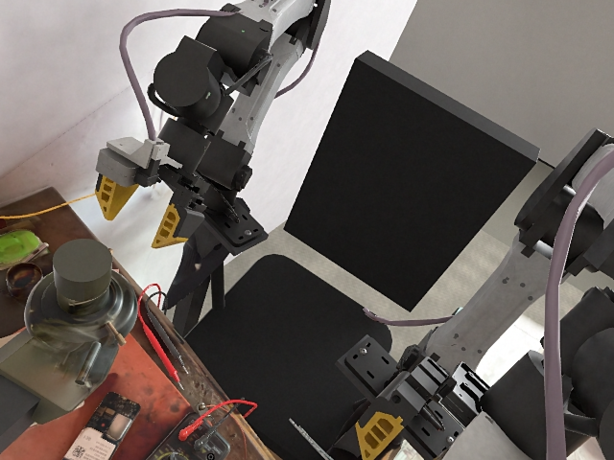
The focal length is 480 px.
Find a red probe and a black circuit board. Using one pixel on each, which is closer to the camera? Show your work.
Red probe: at (147, 329), depth ≈ 68.7 cm
Black circuit board: at (107, 427), depth ≈ 56.7 cm
Depths: 56.7 < 68.7
Closer to the camera: black circuit board
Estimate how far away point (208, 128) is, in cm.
56.7
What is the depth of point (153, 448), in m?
0.573
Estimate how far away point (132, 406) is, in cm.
59.1
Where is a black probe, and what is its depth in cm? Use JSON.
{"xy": [159, 332], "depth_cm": 69.0}
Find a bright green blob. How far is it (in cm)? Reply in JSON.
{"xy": [11, 248], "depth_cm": 68.0}
